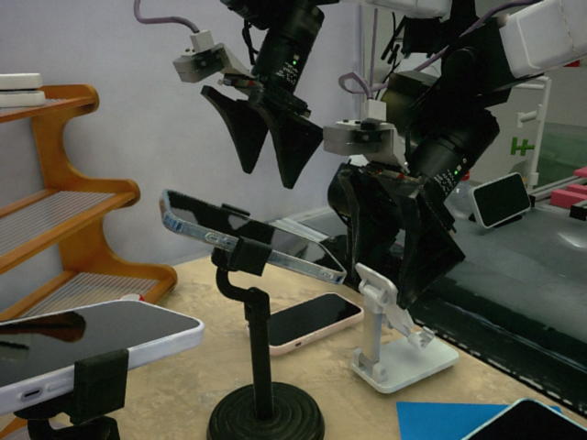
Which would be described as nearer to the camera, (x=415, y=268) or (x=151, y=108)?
(x=415, y=268)

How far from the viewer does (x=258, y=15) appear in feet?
1.818

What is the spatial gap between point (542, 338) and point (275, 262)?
1.335 feet

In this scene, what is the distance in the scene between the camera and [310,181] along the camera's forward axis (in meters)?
1.079

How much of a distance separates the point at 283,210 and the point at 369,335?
1.820 ft

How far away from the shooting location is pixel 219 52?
0.552 m

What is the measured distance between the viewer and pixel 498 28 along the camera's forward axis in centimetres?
44.4

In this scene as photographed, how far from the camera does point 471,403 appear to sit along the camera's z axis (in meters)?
0.521

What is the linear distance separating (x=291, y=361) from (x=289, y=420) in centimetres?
12.2

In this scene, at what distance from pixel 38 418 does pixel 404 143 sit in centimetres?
60.2

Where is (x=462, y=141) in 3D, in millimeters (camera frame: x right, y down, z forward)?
(166, -77, 499)

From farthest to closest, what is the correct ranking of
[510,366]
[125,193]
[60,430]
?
[125,193], [510,366], [60,430]

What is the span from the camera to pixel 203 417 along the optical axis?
0.519 meters

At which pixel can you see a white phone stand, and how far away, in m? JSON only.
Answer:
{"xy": [371, 364], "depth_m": 0.534}

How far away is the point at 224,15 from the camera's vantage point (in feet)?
2.839

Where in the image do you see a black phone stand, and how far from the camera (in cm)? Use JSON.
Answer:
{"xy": [252, 408], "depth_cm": 49.8}

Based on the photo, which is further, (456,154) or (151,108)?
(151,108)

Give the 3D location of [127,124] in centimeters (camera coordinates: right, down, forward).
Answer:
(-26.7, -15.5, 82.3)

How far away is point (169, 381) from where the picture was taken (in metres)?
0.575
